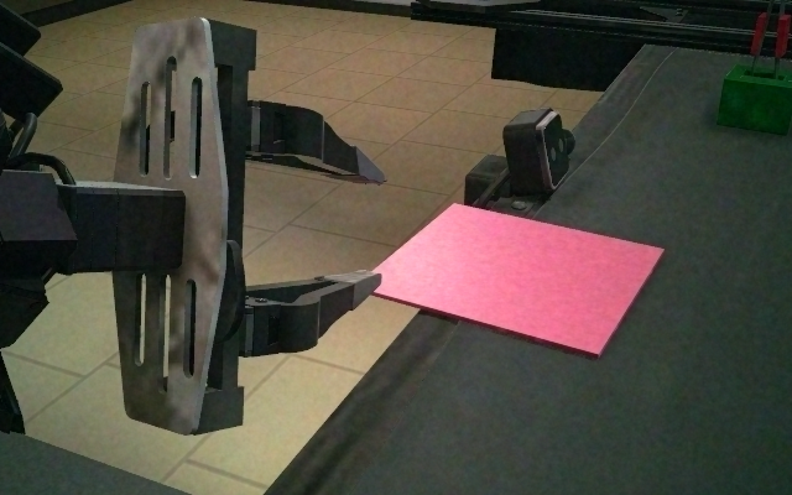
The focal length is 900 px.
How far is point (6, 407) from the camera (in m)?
0.281
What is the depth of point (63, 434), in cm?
154.7
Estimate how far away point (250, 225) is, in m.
2.293
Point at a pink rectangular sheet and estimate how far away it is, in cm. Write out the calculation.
Position in the image: (472, 259)
Edge pixels: (407, 241), (632, 304)
Size in the image = √((632 − 407)² + (304 − 241)²) = 234 px
Real size ≈ 13.0 cm
Distance = focal length × real size / size in the image = 900 × 13.0 / 234 = 50.0 cm
